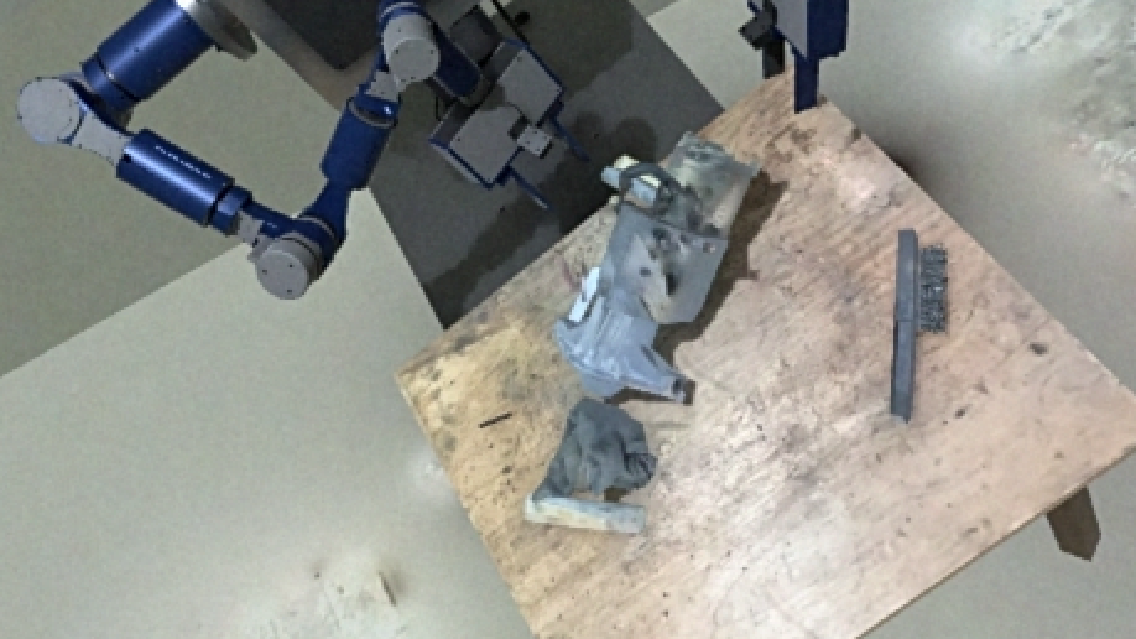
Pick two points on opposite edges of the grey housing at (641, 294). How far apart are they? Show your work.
Real size: about 31.6 cm
Opposite edges: (607, 395), (695, 136)
Size in pixels = sqrt((695 - 607)^2 + (395 - 136)^2) = 274 px
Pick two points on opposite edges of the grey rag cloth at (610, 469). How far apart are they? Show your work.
Real size: about 11.5 cm
Opposite edges: (559, 446), (646, 485)
Size in pixels = sqrt((646 - 559)^2 + (485 - 446)^2) = 95 px
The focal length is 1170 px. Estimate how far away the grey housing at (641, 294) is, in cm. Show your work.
Depth = focal length * real size / size in pixels = 1170 * 31.6 / 274 = 134.9 cm
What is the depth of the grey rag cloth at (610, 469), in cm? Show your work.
Depth = focal length * real size / size in pixels = 1170 * 11.5 / 95 = 141.6 cm
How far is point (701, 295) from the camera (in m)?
1.354
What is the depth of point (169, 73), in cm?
135.6
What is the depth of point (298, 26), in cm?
132.6
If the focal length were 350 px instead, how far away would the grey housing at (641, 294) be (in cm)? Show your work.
Depth = focal length * real size / size in pixels = 350 * 31.6 / 274 = 40.4 cm
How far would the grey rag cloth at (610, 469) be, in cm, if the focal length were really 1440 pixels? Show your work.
Depth = focal length * real size / size in pixels = 1440 * 11.5 / 95 = 174.3 cm
